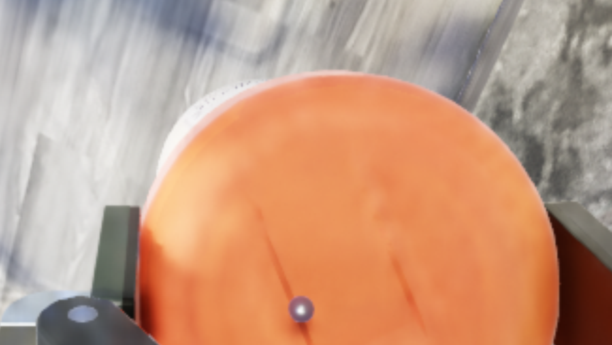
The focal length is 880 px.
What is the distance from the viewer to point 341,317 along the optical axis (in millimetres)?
150

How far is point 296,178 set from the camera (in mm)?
146

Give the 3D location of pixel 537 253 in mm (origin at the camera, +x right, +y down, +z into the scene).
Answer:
(37, 13, 153)

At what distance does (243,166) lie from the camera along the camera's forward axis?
0.144m

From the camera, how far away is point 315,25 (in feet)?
4.041

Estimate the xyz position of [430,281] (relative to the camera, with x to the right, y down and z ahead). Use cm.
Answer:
(1.9, 1.7, 15.1)

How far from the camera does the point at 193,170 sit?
145 millimetres

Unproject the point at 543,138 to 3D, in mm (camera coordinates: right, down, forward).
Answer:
(76, -12, 305)

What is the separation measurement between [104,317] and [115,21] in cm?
125.9

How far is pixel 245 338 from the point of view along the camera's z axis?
0.148 meters

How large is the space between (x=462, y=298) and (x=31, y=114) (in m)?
1.371

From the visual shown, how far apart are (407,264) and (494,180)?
0.065 feet

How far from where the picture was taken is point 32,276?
5.118ft

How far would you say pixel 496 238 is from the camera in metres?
0.152

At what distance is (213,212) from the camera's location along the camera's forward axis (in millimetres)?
144
